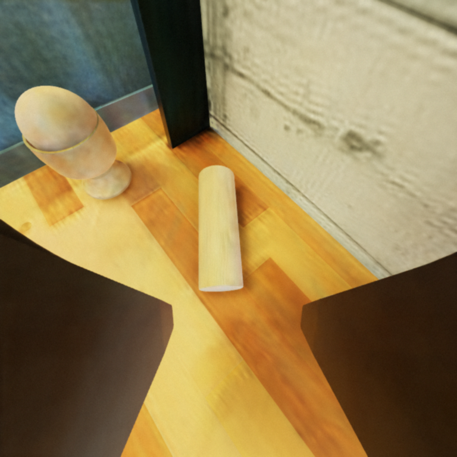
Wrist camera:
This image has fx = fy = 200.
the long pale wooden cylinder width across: 1.1 inches
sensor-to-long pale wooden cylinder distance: 5.7 inches
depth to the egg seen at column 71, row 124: 4.7 inches
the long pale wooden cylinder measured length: 3.5 inches
